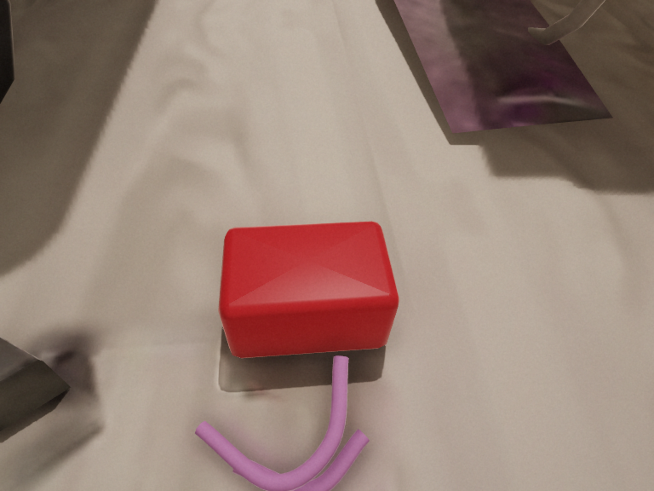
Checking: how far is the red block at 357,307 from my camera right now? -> Its depth is about 15.9 cm.
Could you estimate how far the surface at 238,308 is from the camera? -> Depth: 15.5 cm.
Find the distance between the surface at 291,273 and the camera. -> 16.6 cm from the camera.
